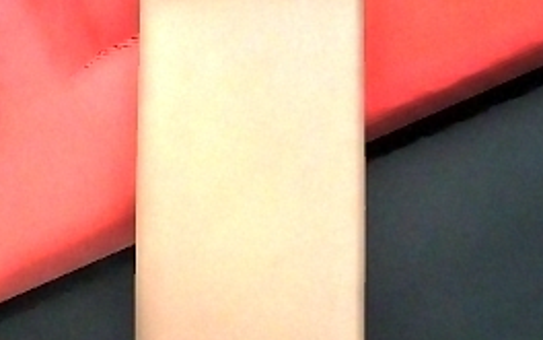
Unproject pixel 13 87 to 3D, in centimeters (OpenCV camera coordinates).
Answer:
(-2.5, -0.8, 11.9)

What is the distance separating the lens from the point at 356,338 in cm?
11.0

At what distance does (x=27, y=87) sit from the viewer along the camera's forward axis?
11.9cm

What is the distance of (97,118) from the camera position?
11.9 centimetres

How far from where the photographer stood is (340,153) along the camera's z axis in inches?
4.41

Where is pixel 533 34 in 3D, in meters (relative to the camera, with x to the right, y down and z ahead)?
(0.025, -0.013, 0.119)

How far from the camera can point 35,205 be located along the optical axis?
0.389ft

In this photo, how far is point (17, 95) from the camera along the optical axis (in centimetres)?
11.9

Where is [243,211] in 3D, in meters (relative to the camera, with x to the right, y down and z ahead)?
(-0.002, 0.004, 0.111)

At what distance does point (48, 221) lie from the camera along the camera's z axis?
0.12 metres

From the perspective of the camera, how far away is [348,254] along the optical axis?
111mm

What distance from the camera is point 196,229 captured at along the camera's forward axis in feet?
0.36
